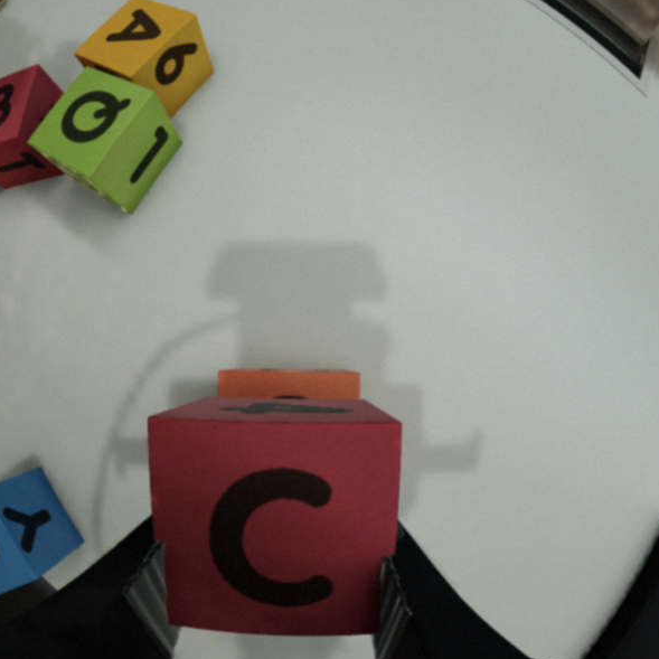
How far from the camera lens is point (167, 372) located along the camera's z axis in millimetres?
187

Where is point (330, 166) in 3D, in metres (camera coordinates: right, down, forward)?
(0.001, -0.085, 0.200)

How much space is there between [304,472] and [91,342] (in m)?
0.17

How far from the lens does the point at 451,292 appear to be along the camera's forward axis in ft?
0.65

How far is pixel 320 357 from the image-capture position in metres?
0.19

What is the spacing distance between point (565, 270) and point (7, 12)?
1.614 feet

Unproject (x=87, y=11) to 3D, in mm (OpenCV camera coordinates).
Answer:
(-180, -245, 202)

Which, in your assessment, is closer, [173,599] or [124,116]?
[173,599]

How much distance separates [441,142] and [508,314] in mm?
101

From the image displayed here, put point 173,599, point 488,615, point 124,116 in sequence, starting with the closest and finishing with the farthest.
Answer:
point 173,599, point 124,116, point 488,615

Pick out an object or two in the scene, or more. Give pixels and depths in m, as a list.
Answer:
- blue letter block (41, 533): 0.148 m
- red letter block (303, 486): 0.074 m
- green letter block (102, 115): 0.144 m

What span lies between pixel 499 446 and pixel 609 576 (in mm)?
145

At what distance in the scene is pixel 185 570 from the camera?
2.77 inches

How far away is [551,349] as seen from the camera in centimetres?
19.9

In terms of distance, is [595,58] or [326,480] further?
[595,58]

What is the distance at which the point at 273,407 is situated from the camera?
0.10m

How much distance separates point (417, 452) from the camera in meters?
0.19

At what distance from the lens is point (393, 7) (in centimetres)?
21.3
